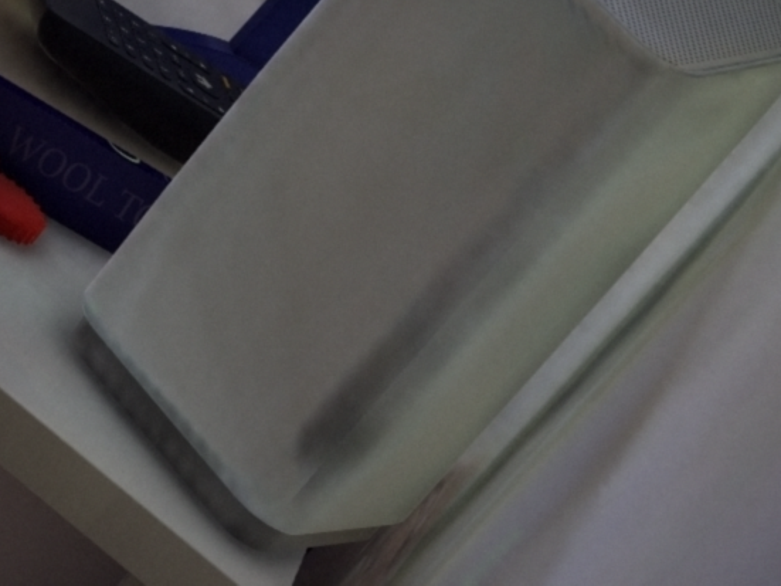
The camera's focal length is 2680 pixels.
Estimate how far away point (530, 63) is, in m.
0.758
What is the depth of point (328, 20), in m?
0.789
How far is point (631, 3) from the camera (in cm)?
76.7
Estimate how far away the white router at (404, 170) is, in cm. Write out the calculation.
Real size ≈ 12.8 cm
Edges: (274, 55), (578, 325)
Apparent size = √((578 − 274)² + (325 − 55)²) = 407 px
Depth = focal length × real size ÷ apparent size = 2680 × 12.8 ÷ 407 = 84.3 cm
